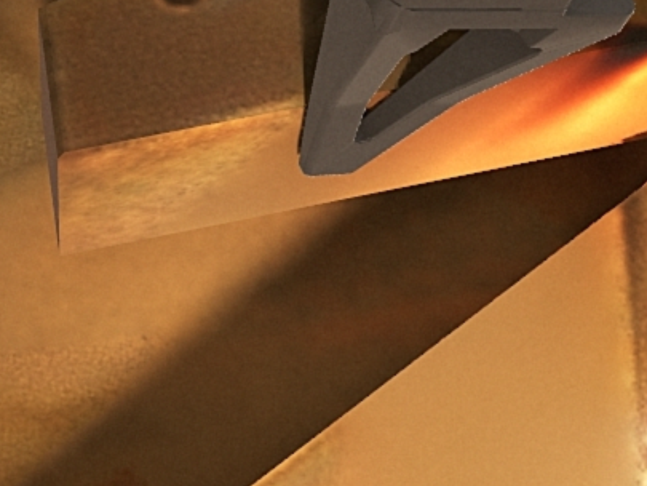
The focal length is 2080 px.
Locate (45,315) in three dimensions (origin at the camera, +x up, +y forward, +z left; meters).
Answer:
(-0.019, 0.534, 0.072)

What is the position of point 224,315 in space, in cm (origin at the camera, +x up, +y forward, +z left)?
(-1.9, 53.9, 2.6)

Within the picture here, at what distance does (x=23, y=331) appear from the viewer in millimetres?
531

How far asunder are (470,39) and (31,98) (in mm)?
157

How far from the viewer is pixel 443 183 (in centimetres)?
56.5

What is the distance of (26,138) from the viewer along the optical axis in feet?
1.831

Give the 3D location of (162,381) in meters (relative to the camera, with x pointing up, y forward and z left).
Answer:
(-0.035, 0.529, 0.041)

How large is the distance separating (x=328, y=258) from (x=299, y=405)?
4.3 centimetres

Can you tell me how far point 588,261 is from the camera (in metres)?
0.490

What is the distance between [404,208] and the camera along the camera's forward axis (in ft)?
1.837

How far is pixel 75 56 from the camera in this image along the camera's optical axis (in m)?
0.462

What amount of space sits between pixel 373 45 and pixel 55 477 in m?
0.161

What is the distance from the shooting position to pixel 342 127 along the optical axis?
454 mm

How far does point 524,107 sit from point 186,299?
0.107 metres

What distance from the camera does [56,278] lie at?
53.9 cm

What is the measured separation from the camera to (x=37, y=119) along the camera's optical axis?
561 millimetres

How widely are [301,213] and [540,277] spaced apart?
0.295 feet
